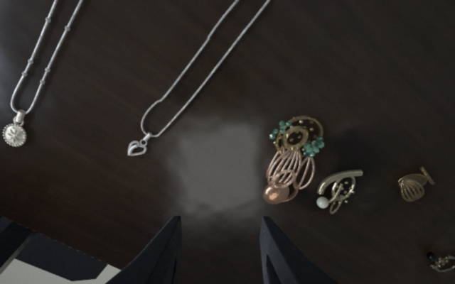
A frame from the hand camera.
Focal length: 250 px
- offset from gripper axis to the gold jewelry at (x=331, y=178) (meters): right 0.070 and down 0.011
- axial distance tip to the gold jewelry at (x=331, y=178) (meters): 0.049
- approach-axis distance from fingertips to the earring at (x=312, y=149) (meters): 0.046
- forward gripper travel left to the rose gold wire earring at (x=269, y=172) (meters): 0.047
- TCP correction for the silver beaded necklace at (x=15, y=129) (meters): left 0.117 and up 0.024
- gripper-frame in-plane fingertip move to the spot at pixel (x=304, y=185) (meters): right 0.054 and down 0.016
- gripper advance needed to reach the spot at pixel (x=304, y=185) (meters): 0.050
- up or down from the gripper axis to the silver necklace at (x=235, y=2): up
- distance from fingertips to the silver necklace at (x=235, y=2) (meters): 0.103
